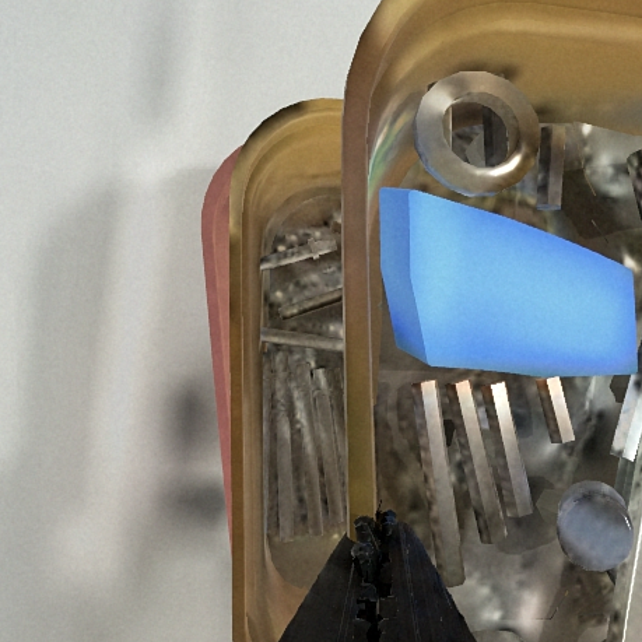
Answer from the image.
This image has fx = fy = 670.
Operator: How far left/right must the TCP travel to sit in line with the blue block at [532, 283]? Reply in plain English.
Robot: Looks like 2.7 centimeters right.
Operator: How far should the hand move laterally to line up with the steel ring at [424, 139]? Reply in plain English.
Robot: About 0.7 centimeters right.
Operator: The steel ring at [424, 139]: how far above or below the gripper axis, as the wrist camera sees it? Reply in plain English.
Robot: 5.0 centimeters up.
